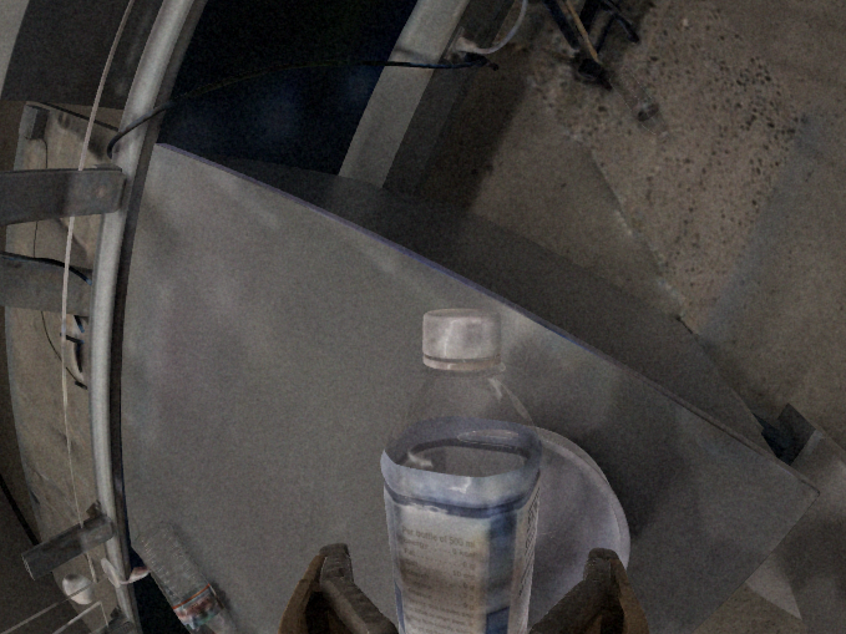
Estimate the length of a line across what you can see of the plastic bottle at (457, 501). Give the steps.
True size ≈ 6.4 cm
Edges: (385, 501), (539, 502)
Size in pixels = √((539 - 385)² + (502 - 501)²) = 154 px
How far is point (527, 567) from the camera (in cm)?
19.4
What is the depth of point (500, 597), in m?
0.177
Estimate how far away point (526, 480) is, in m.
0.167
